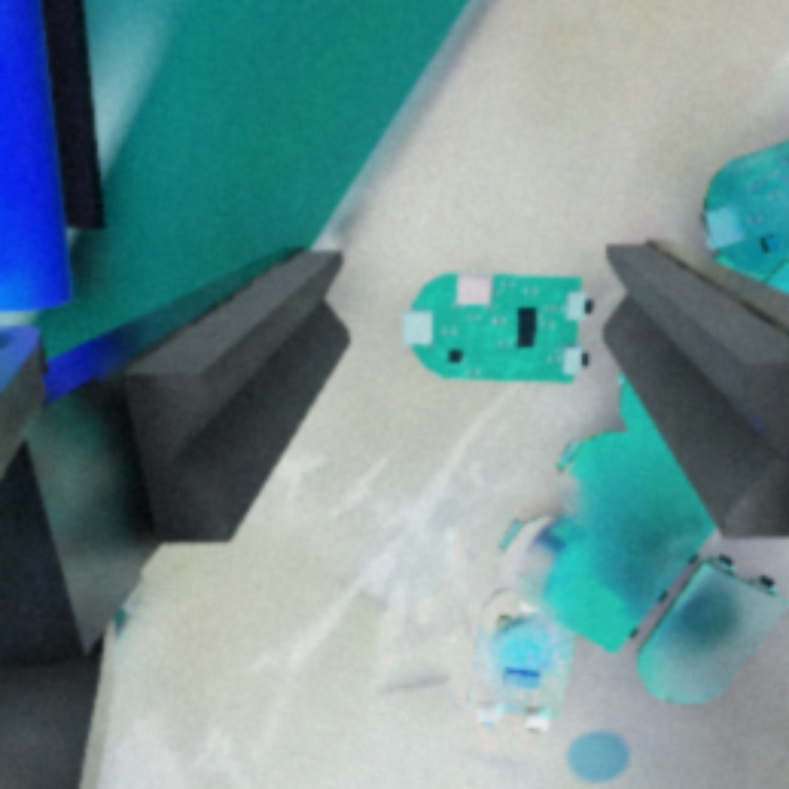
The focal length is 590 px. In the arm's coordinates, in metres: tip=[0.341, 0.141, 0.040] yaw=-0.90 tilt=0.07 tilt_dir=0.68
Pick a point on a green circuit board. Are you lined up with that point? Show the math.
Green circuit board: pixel (449, 312)
Spot straight below the gripper: (475, 287)
Error right in the image ≈ -0.006 m
Error up in the image ≈ -0.006 m
Image right, in the arm's axes = (cos(yaw), sin(yaw)) = (cos(-0.90), sin(-0.90)) = (0.622, -0.783)
Image up, in the arm's axes = (-sin(yaw), cos(yaw)) = (0.783, 0.622)
Move = error right * image right + error up * image up = -0.006 * (0.622, -0.783) + (-0.006) * (0.783, 0.622) = (-0.008, 0.001) m
Goal = tip + move = (0.341, 0.141) + (-0.008, 0.001) = (0.333, 0.142) m
Distance to move = sqrt((-0.008)^2 + 0.001^2) = 0.008 m
Lined up (within 0.02 m)? 0.008 < 0.02, so yes
